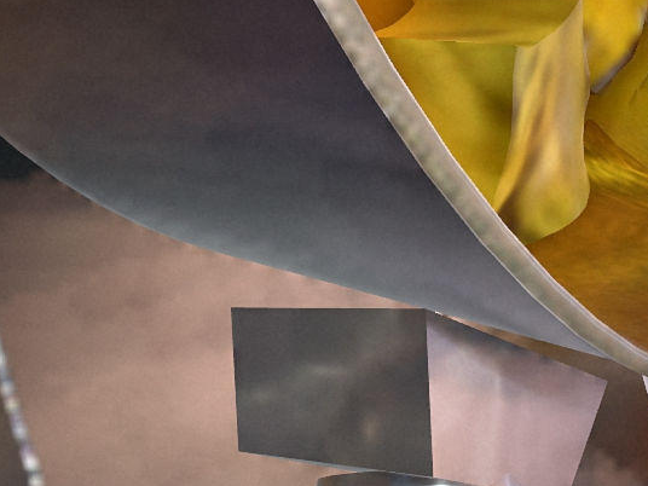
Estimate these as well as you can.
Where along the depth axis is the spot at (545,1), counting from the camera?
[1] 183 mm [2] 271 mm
1
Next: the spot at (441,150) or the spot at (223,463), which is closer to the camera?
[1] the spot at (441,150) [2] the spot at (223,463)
1
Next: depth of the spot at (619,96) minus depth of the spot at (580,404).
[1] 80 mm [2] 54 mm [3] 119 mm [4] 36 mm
1
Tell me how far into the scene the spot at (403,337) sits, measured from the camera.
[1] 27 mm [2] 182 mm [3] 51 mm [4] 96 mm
4
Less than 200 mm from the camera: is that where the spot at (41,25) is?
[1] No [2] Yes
2
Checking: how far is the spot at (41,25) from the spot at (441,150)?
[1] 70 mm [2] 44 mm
2
